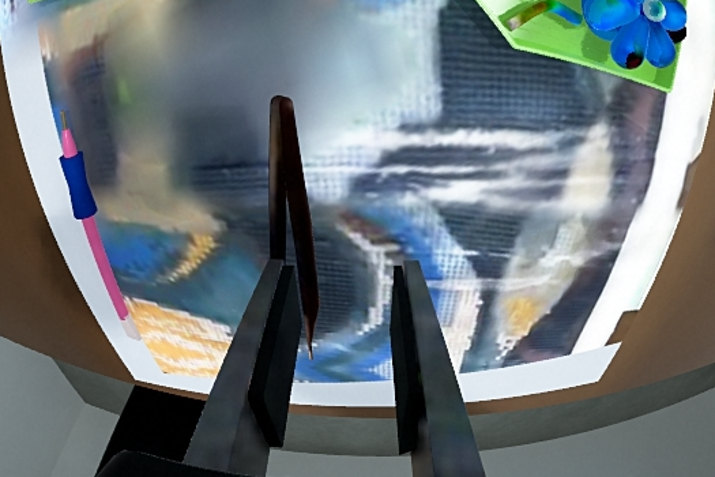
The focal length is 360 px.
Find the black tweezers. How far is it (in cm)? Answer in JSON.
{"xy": [288, 186], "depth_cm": 12.0}
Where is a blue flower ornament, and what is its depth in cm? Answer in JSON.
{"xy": [627, 15], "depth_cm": 7.5}
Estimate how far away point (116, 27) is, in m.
0.096
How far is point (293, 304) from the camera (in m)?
0.090
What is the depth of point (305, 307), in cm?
14.7
